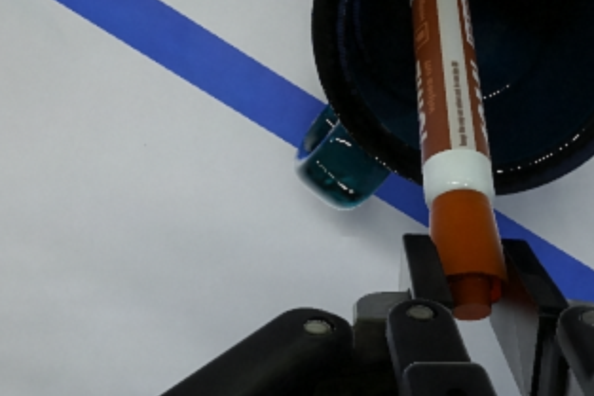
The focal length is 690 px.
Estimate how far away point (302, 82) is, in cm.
30.4
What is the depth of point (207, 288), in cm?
33.0
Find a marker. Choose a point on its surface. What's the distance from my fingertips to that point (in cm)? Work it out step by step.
Where the fingertips would meet: at (461, 275), depth ≈ 16.9 cm
Marker: at (452, 167), depth ≈ 16.8 cm
Forward = object depth - fingertip depth = 16.8 - 16.9 = -0.1 cm
Right of the fingertips ≈ -0.2 cm
Down from the fingertips ≈ -2.6 cm
Total distance = √(forward² + right² + down²) = √((-0.1)² + (-0.2)² + (-2.6)²) = 2.6 cm
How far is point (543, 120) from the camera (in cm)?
24.0
